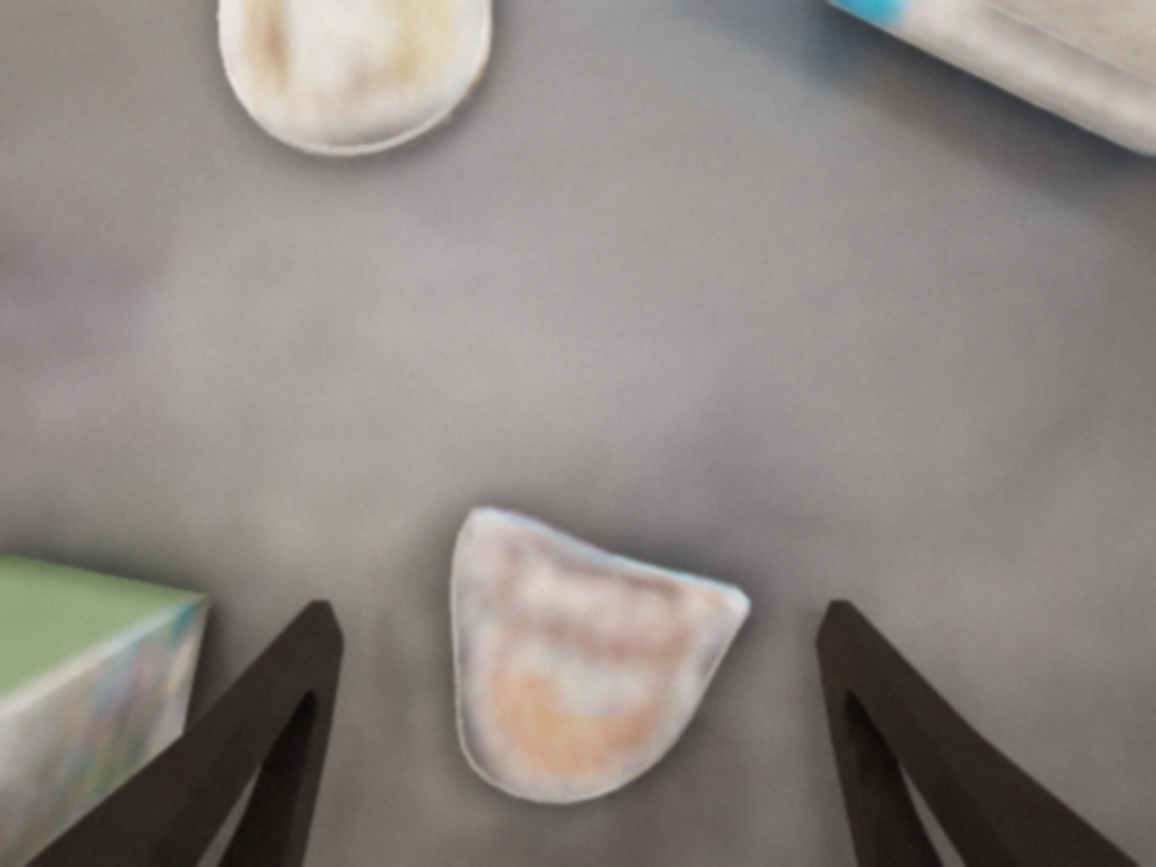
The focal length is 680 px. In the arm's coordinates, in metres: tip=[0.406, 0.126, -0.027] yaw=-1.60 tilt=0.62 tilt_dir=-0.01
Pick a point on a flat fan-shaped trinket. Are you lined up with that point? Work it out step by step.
Flat fan-shaped trinket: at (617, 649)
Going straight down, the gripper lands at: (581, 584)
Gap right in the picture ≈ 0.007 m
Gap up in the picture ≈ -0.014 m
Picture right, in the arm's axes = (cos(yaw), sin(yaw)) = (cos(-1.60), sin(-1.60)) = (-0.029, -1.000)
Picture up, in the arm's axes = (-sin(yaw), cos(yaw)) = (1.000, -0.029)
Move = gap right · picture right + gap up · picture up = 0.007 · (-0.029, -1.000) + (-0.014) · (1.000, -0.029) = (-0.014, -0.007) m
Target = tip + move = (0.406, 0.126) + (-0.014, -0.007) = (0.392, 0.119) m
Distance to move = √((-0.014)² + (-0.007)²) = 0.016 m
Lined up (within 0.02 m)? 0.016 < 0.02, so yes
